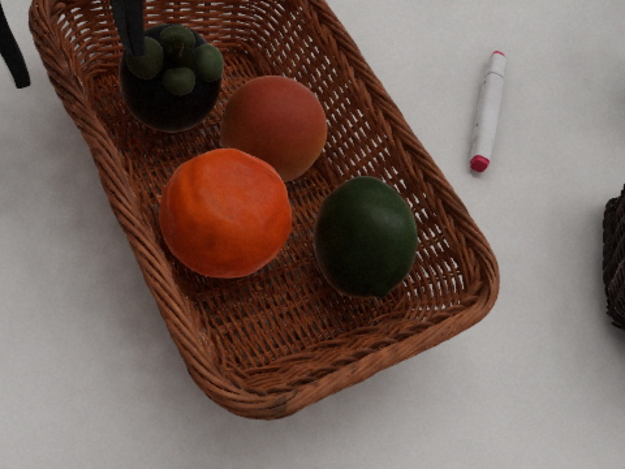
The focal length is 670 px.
distance camera the white marker pen at pixel [495, 80]
(in centimetres) Round it. 60 cm.
The spot at [365, 87]: more than 20 cm from the lens or not? (yes/no) Yes.
What's the range from the camera to the orange mandarin at pixel [242, 192]? (in centimetres) Round it. 36 cm.
how much farther is the spot at [621, 198] compared to the dark mangosteen at pixel [175, 76]
(in centimetres) Round it. 18 cm.
Pick the farther one: the spot at [522, 203] or the spot at [402, 416]. The spot at [522, 203].
